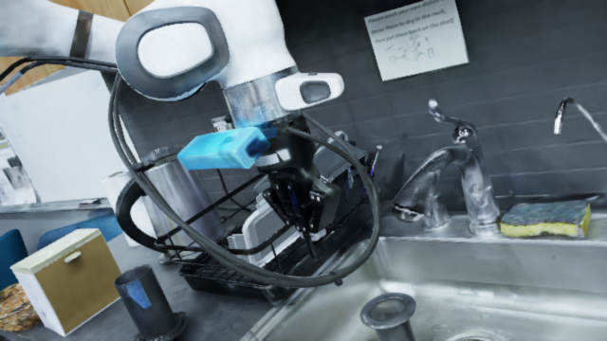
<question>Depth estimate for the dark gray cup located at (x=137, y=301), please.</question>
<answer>77.8 centimeters.</answer>
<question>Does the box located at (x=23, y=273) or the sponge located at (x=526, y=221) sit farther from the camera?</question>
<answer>The box.</answer>
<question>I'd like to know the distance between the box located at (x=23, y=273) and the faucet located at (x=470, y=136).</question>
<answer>89.1 centimeters.</answer>
